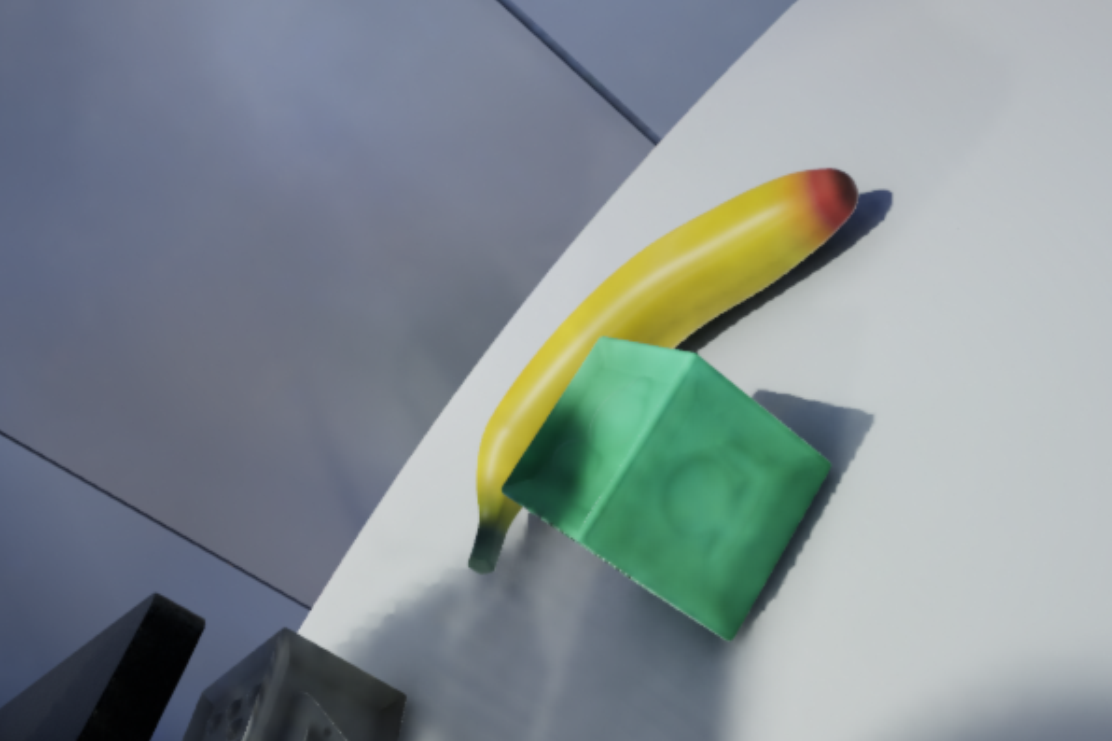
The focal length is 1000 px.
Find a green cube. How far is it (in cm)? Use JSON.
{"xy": [691, 489], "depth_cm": 24.7}
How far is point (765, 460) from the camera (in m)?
0.259
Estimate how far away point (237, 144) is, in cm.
123.1
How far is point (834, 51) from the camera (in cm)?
42.7
